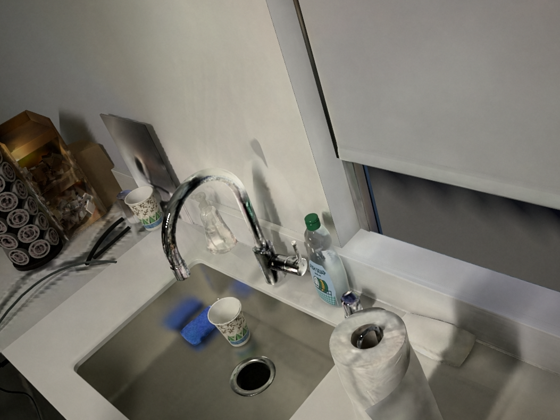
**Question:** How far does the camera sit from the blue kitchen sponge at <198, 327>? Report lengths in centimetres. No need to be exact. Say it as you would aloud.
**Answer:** one hundred fifty-five centimetres

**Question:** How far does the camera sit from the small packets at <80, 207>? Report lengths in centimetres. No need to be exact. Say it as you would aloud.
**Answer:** one hundred eighty-three centimetres

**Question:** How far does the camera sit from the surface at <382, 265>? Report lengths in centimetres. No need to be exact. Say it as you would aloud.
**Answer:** one hundred seventeen centimetres

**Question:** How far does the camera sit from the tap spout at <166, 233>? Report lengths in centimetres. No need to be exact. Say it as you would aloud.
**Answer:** one hundred nine centimetres

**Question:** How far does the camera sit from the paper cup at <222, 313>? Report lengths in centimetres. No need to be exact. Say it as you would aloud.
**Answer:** one hundred forty-nine centimetres

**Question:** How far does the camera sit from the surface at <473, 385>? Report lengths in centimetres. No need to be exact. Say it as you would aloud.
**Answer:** one hundred one centimetres

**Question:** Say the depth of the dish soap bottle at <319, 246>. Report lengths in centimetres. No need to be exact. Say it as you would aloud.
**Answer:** one hundred seventeen centimetres

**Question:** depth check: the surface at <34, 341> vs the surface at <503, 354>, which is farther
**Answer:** the surface at <34, 341>

